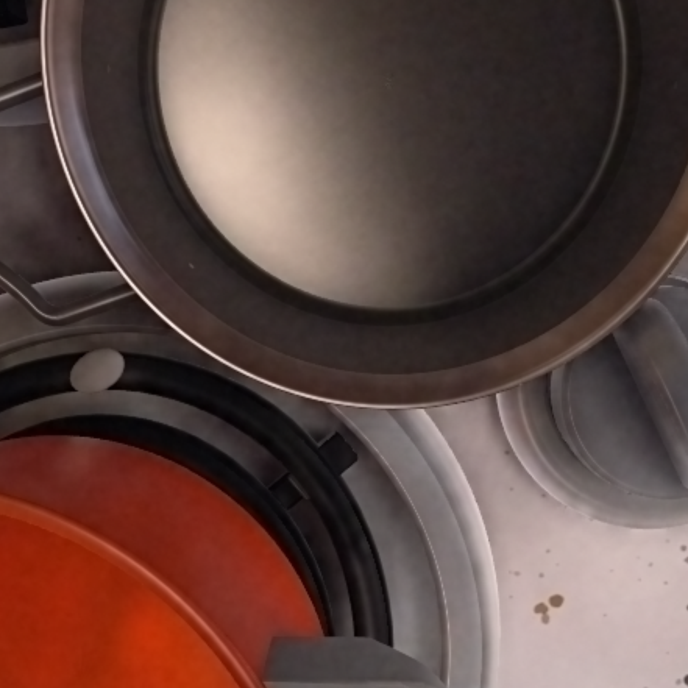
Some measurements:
Please estimate how far the point at (181, 189) lies from the metal pot seen at (403, 223). [millimetres] Answer: About 40 millimeters.
Please report the distance between the lens and the metal pot seen at (403, 223). [millimetres] Answer: About 154 millimeters.
Can you tell if the point at (687, 492) is more than 300 millimeters away from the camera? Answer: No.
